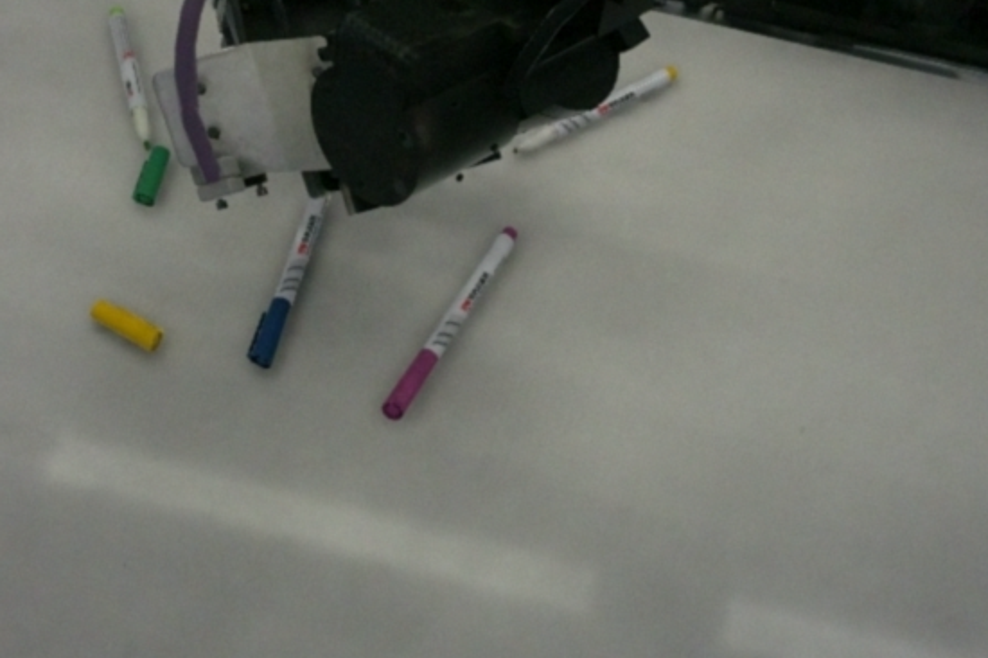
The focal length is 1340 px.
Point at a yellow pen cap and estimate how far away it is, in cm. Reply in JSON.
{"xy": [137, 329], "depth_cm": 69.2}
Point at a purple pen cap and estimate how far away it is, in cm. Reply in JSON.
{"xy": [405, 387], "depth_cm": 67.5}
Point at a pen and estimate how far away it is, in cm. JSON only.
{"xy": [123, 45], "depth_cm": 84.2}
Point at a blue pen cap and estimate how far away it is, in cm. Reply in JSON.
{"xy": [272, 329], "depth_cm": 69.7}
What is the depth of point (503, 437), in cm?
67.7
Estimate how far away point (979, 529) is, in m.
0.661
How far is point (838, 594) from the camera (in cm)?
63.1
